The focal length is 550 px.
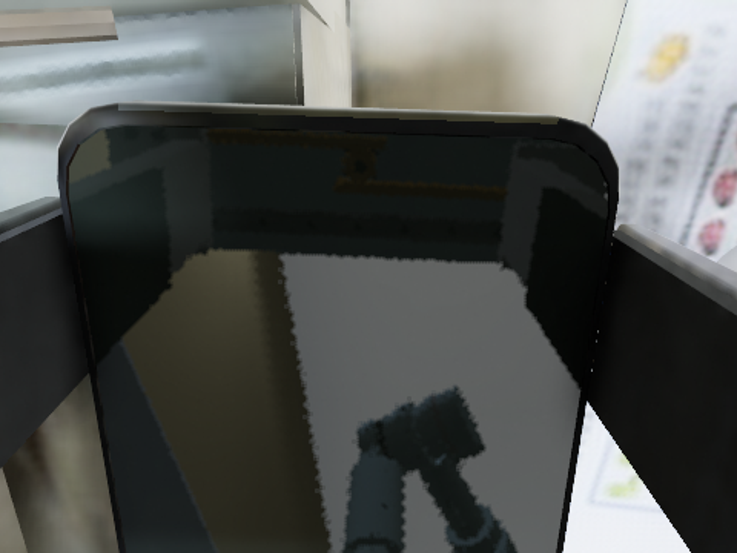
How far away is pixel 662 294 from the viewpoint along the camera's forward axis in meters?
0.072

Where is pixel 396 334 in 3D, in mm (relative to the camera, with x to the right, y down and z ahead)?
(5, 9, 89)

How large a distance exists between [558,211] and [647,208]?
0.100 m

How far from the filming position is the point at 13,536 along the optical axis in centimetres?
11.5

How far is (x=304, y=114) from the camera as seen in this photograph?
0.077 metres

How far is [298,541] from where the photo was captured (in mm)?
104

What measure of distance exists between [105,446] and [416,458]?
54mm

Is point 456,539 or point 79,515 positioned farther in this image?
point 79,515

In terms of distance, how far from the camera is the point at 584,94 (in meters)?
0.155

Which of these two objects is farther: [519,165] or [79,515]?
[79,515]

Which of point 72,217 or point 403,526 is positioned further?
point 403,526

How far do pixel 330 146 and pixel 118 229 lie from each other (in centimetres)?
3.4

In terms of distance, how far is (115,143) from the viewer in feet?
0.259

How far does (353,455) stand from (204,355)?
0.102ft

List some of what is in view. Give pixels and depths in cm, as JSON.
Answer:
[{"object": "black phone", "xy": [447, 320], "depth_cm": 8.8}]

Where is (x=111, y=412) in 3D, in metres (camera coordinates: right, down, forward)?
(-0.044, 0.023, 0.094)

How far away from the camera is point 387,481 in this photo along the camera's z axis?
0.099 metres

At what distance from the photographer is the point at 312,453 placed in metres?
0.097
